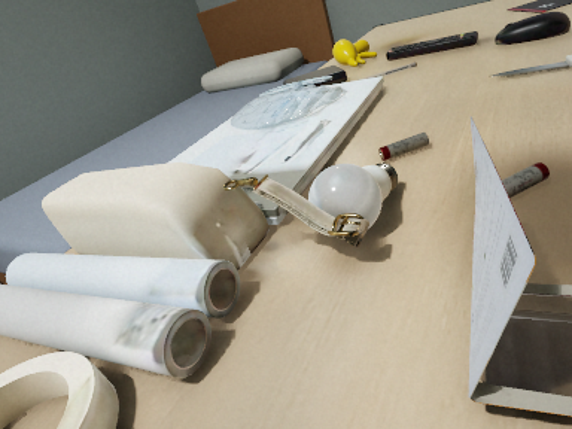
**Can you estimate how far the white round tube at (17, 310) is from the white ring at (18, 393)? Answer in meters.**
approx. 0.063 m

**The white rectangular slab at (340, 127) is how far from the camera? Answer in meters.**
approx. 0.435 m

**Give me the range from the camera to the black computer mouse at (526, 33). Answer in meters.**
approx. 0.555 m

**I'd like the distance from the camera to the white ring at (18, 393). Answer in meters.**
approx. 0.236 m

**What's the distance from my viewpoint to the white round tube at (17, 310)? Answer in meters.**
approx. 0.276 m

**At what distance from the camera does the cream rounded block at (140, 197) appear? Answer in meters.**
approx. 0.281 m

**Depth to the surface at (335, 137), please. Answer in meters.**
approx. 0.419 m

